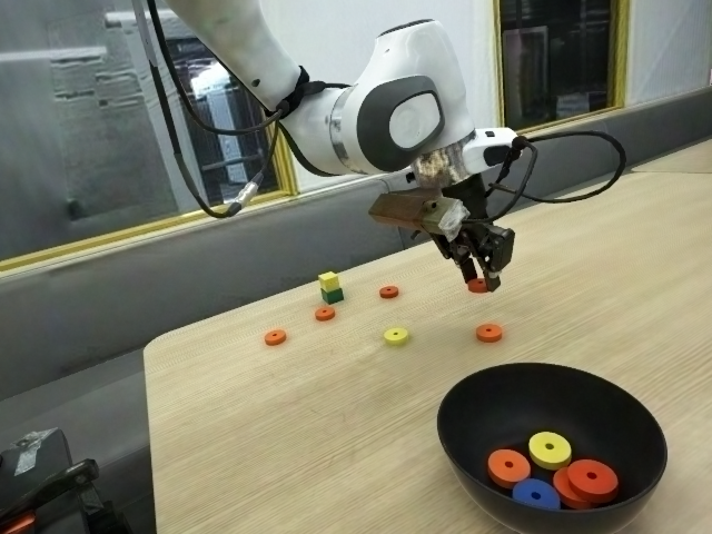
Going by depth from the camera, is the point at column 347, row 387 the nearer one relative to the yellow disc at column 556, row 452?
No
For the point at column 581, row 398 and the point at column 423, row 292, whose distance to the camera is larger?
point at column 423, row 292
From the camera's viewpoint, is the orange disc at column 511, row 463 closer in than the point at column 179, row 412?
Yes
